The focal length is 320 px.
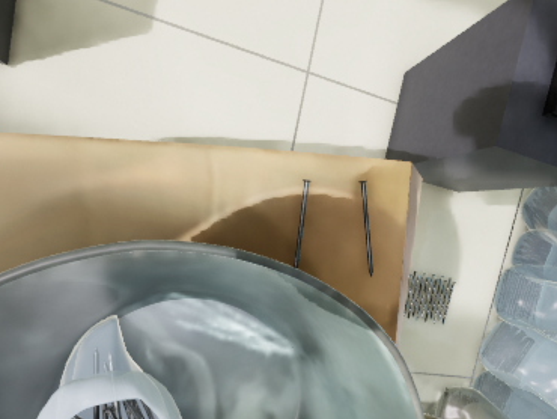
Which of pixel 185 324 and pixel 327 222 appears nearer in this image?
pixel 185 324

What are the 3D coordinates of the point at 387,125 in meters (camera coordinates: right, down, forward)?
(0.162, -0.114, 0.477)

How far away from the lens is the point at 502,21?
0.316 metres

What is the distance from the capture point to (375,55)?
473 mm

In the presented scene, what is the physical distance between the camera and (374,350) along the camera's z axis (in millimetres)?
150

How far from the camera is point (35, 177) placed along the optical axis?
0.203 metres

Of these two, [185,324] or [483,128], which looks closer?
[185,324]

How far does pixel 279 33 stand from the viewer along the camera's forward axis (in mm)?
447

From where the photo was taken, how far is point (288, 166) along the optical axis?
0.761 ft

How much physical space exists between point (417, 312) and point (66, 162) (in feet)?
1.611

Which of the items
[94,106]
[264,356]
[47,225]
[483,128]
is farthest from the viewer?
[94,106]

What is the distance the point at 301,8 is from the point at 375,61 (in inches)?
4.67

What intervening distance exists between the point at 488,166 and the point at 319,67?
0.248 m

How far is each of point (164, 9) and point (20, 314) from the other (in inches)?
15.32

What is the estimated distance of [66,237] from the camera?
205 mm

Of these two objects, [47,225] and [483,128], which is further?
[483,128]

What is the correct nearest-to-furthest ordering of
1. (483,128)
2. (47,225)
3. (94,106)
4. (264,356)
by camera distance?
(47,225), (264,356), (483,128), (94,106)

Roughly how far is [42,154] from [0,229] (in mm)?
51

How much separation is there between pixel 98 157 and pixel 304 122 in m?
0.296

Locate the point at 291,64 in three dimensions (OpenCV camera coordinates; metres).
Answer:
(0.021, -0.182, 0.450)

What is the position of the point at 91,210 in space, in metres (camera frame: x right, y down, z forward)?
(-0.115, 0.004, 0.208)

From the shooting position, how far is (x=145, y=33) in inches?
16.39

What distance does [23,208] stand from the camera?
0.201 metres
